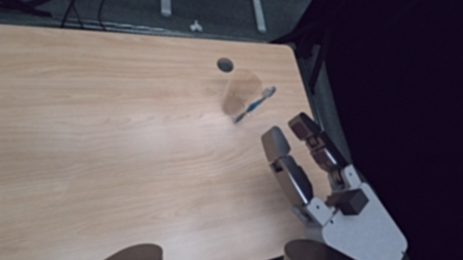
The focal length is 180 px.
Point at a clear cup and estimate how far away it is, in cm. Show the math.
Pixel: (239, 80)
Edge pixels: (232, 121), (250, 70)
Size in the image = √((250 − 232)² + (121 − 70)²) = 54 px
Actual size ≈ 12.6 cm
Depth = focal length × actual size ÷ size in the image = 180 × 12.6 ÷ 54 = 42.0 cm
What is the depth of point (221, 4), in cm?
145.5
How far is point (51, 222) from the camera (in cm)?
32.7
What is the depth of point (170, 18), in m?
1.271
